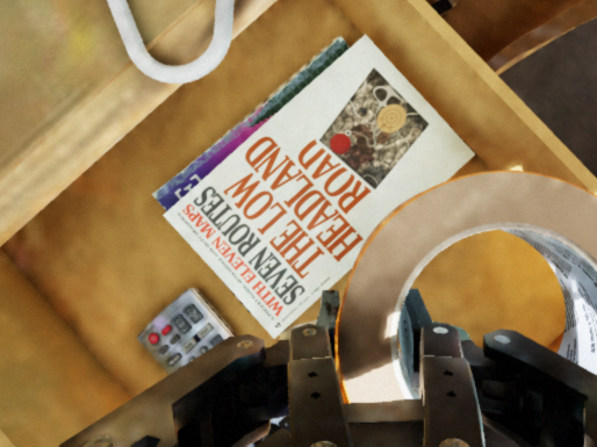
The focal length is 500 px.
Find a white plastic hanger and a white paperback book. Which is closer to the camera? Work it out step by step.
White plastic hanger: at (162, 73), depth ~ 19.8 cm
White paperback book: at (290, 207), depth ~ 32.0 cm
Depths: 19.8 < 32.0
Closer to the camera: white plastic hanger
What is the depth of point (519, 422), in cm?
14.4
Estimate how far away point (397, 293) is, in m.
0.169
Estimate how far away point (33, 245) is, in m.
0.363
